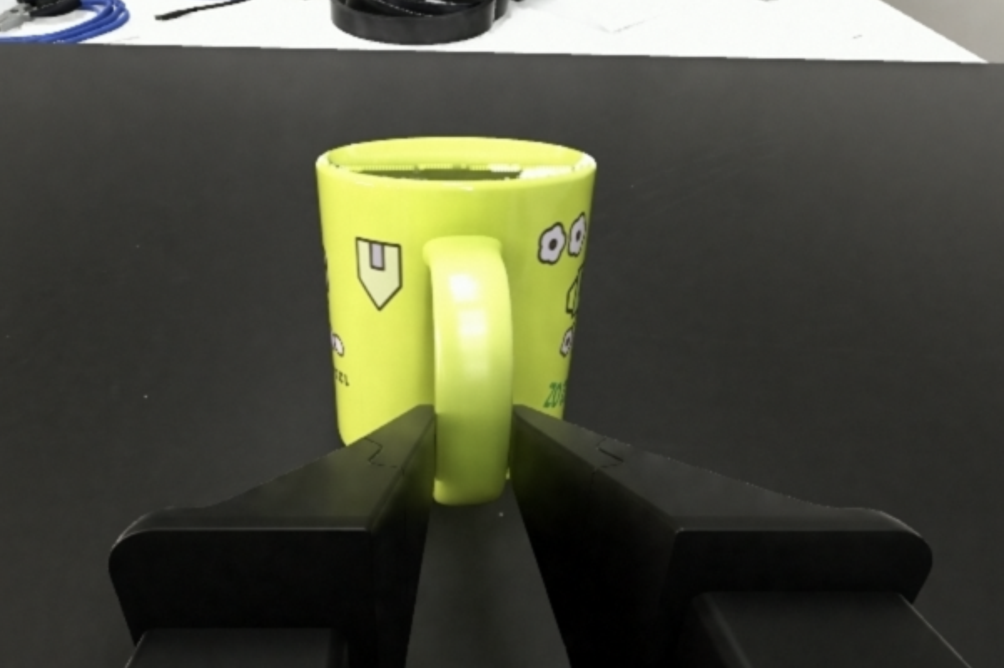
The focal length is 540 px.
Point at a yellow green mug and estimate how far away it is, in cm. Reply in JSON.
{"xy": [411, 324], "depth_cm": 14.7}
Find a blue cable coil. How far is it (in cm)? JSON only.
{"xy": [106, 20], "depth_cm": 63.0}
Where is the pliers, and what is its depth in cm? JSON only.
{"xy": [72, 2], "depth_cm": 64.5}
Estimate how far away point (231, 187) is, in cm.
34.8
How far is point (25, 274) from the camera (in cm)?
28.8
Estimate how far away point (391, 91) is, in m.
0.454
